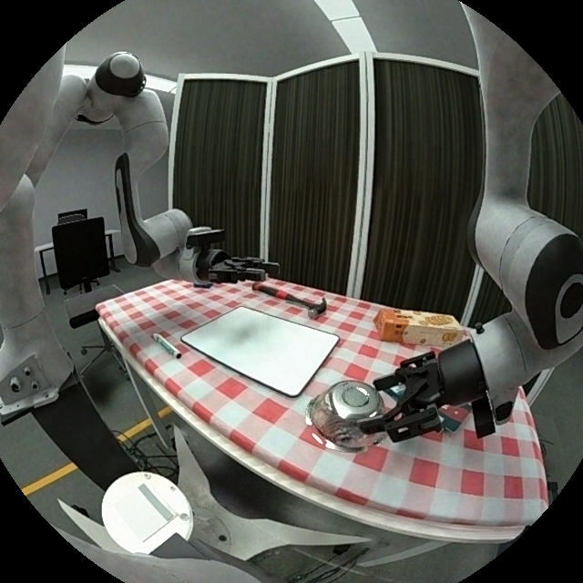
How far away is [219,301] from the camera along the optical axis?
0.69 metres

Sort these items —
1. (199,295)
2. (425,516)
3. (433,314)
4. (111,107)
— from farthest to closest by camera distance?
(199,295), (433,314), (111,107), (425,516)

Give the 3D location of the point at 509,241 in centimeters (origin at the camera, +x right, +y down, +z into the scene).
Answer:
(19.5, -4.4, 13.8)

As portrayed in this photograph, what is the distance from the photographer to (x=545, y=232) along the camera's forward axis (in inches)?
3.87

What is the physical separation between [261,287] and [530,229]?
71.4cm

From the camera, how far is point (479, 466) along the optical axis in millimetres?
182

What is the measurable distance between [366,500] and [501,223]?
0.34m

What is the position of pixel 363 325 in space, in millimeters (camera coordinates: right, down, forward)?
(191, 91, 592)

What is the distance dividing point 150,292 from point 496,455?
99.7 cm

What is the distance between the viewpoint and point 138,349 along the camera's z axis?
420 mm

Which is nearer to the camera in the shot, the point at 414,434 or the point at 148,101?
the point at 414,434

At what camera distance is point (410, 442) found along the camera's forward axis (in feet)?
0.83

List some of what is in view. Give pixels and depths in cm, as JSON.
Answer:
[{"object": "whiteboard", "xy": [253, 351], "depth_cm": 45.6}]

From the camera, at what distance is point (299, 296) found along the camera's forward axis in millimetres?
763

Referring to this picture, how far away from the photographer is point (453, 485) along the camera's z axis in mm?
170

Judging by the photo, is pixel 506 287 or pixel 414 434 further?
pixel 414 434

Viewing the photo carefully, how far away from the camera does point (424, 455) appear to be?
8.97 inches

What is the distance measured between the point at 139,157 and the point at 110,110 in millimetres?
155
